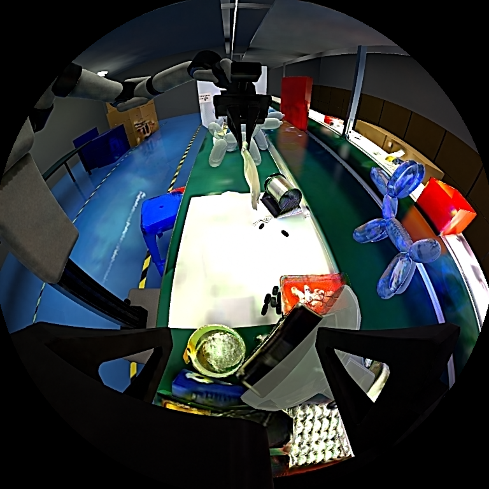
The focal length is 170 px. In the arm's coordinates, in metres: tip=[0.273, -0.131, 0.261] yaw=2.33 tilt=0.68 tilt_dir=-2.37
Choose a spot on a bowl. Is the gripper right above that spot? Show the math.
Bowl: at (218, 357)
Going straight down, the gripper lands at: (245, 352)
Error right in the picture ~ -0.041 m
Error up in the picture ~ -0.010 m
Picture right, in the arm's axes = (cos(yaw), sin(yaw)) = (cos(2.33), sin(2.33)) = (-0.688, 0.725)
Picture up, in the arm's axes = (-sin(yaw), cos(yaw)) = (-0.725, -0.688)
Move = error right * picture right + error up * picture up = -0.041 * (-0.688, 0.725) + (-0.010) * (-0.725, -0.688) = (0.035, -0.023) m
Goal = tip + move = (0.273, -0.131) + (0.035, -0.023) = (0.308, -0.154) m
Distance to move = sqrt(0.035**2 + (-0.023)**2) = 0.042 m
Lined up (within 0.02 m)? 0.042 >= 0.02, so no
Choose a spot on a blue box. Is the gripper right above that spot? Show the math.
Blue box: at (215, 395)
Going straight down, the gripper lands at: (245, 352)
Error right in the picture ~ -0.041 m
Error up in the picture ~ -0.068 m
Picture right, in the arm's axes = (cos(yaw), sin(yaw)) = (cos(2.33), sin(2.33)) = (-0.688, 0.725)
Picture up, in the arm's axes = (-sin(yaw), cos(yaw)) = (-0.725, -0.688)
Move = error right * picture right + error up * picture up = -0.041 * (-0.688, 0.725) + (-0.068) * (-0.725, -0.688) = (0.078, 0.017) m
Goal = tip + move = (0.273, -0.131) + (0.078, 0.017) = (0.351, -0.114) m
Distance to move = sqrt(0.078**2 + 0.017**2) = 0.080 m
Lined up (within 0.02 m)? 0.080 >= 0.02, so no
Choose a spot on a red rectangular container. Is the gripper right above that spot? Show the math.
Red rectangular container: at (332, 280)
Going straight down, the gripper lands at: (245, 352)
Error right in the picture ~ 0.180 m
Error up in the picture ~ 0.128 m
Picture right, in the arm's axes = (cos(yaw), sin(yaw)) = (cos(2.33), sin(2.33)) = (-0.688, 0.725)
Picture up, in the arm's axes = (-sin(yaw), cos(yaw)) = (-0.725, -0.688)
Move = error right * picture right + error up * picture up = 0.180 * (-0.688, 0.725) + 0.128 * (-0.725, -0.688) = (-0.217, 0.042) m
Goal = tip + move = (0.273, -0.131) + (-0.217, 0.042) = (0.056, -0.089) m
Distance to move = sqrt((-0.217)**2 + 0.042**2) = 0.221 m
Lined up (within 0.02 m)? 0.221 >= 0.02, so no
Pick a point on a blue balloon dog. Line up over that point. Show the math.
Blue balloon dog: at (400, 181)
Going straight down, the gripper lands at: (245, 352)
Error right in the picture ~ 0.301 m
Error up in the picture ~ 0.219 m
Picture right, in the arm's axes = (cos(yaw), sin(yaw)) = (cos(2.33), sin(2.33)) = (-0.688, 0.725)
Picture up, in the arm's axes = (-sin(yaw), cos(yaw)) = (-0.725, -0.688)
Move = error right * picture right + error up * picture up = 0.301 * (-0.688, 0.725) + 0.219 * (-0.725, -0.688) = (-0.366, 0.068) m
Goal = tip + move = (0.273, -0.131) + (-0.366, 0.068) = (-0.093, -0.063) m
Distance to move = sqrt((-0.366)**2 + 0.068**2) = 0.372 m
Lined up to begin with (within 0.02 m)? 0.372 >= 0.02, so no
